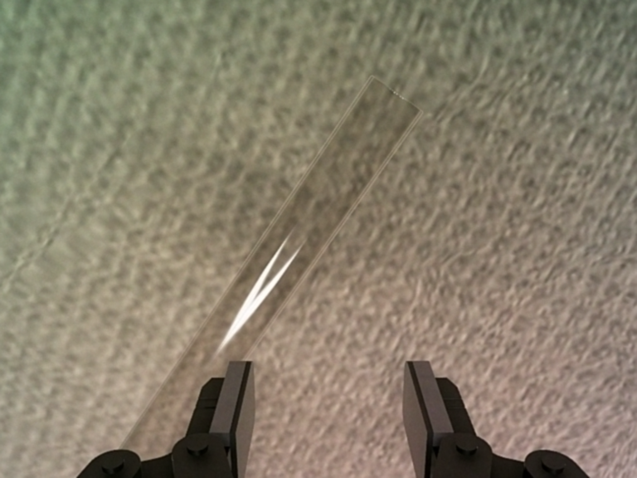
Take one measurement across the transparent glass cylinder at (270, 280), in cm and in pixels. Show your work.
Real span ≈ 1.9 cm
Endpoints: (244, 262), (291, 295)
Span in the image = √((291 - 244)² + (295 - 262)²) = 57 px
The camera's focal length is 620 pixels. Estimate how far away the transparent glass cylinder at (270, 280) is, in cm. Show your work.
Depth = focal length × real span / span in the image = 620 × 1.9 / 57 = 20.7 cm
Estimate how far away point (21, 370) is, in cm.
23.2
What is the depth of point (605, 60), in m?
0.201
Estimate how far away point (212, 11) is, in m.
0.194
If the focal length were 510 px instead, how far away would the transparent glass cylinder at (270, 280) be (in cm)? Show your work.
Depth = focal length × real span / span in the image = 510 × 1.9 / 57 = 17.0 cm
